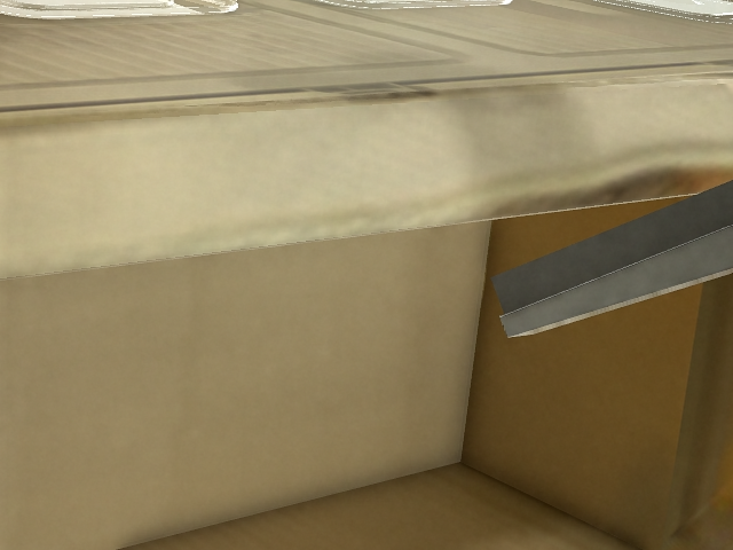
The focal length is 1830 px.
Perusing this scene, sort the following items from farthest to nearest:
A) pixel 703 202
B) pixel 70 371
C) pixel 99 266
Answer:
pixel 70 371 → pixel 99 266 → pixel 703 202

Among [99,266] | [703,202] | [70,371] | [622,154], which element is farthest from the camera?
[70,371]

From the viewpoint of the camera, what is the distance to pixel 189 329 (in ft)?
2.53

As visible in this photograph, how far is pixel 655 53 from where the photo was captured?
0.54 metres

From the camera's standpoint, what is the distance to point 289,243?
420mm

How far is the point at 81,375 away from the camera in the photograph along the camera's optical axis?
2.429ft

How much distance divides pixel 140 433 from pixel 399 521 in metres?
0.14

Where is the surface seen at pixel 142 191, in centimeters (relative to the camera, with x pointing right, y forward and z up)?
(-4.7, 38.6, 1.7)

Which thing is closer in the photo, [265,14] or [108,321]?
[265,14]

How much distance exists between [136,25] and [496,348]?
0.43 metres

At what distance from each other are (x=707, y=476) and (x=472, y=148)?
0.39 meters

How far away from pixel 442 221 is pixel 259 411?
1.230 feet

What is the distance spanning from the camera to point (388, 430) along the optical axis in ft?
2.87

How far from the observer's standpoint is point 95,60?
434mm

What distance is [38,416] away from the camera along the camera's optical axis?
28.79 inches

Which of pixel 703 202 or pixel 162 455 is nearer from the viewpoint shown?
pixel 703 202

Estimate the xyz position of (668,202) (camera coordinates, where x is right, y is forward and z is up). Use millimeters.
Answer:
(132, 804, 32)

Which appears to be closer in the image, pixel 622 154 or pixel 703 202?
pixel 703 202

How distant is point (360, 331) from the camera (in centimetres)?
84.2

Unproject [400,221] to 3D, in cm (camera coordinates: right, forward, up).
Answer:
(0.8, 44.0, 1.3)

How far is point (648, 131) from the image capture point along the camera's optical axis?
0.49 m

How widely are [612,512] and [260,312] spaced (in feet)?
0.63

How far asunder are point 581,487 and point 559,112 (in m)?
0.42
